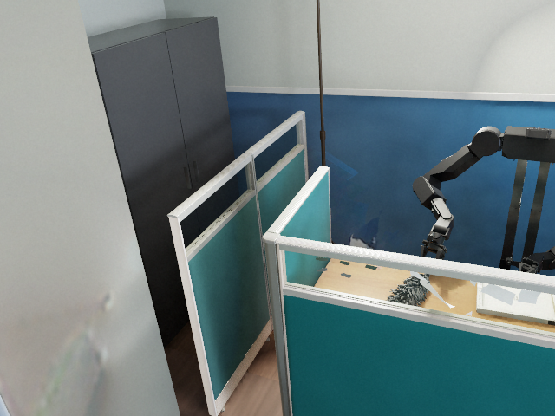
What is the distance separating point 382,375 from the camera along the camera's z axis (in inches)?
72.01

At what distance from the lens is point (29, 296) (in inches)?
61.30

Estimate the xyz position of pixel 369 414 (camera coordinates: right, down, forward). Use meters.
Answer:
(0.368, 0.826, 1.957)

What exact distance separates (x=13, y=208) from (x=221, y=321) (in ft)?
4.049

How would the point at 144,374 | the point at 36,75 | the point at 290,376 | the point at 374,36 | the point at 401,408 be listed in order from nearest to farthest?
1. the point at 36,75
2. the point at 401,408
3. the point at 290,376
4. the point at 144,374
5. the point at 374,36

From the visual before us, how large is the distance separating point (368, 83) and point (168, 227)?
146.5 cm

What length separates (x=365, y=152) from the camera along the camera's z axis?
314.5cm

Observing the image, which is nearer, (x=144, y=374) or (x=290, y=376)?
(x=290, y=376)

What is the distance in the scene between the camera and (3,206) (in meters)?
1.427

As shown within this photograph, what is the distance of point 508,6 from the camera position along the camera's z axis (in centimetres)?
246.7

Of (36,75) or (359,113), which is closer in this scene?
(36,75)

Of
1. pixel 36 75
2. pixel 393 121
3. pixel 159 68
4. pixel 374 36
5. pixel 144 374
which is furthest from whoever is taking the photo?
pixel 393 121

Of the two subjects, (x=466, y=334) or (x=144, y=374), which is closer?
(x=466, y=334)

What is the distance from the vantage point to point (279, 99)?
10.566 ft

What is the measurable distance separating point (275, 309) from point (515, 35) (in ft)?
6.126

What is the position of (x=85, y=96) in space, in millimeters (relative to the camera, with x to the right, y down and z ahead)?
(-665, -386, 1663)

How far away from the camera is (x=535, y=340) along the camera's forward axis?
1518 mm

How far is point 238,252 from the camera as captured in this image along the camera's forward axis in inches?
98.17

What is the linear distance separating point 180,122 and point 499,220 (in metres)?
1.992

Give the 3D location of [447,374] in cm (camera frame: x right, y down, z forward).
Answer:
(58.8, 57.9, 171.0)

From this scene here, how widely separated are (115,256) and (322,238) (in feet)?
3.057

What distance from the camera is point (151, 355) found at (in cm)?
221.1

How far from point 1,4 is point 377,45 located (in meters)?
2.025
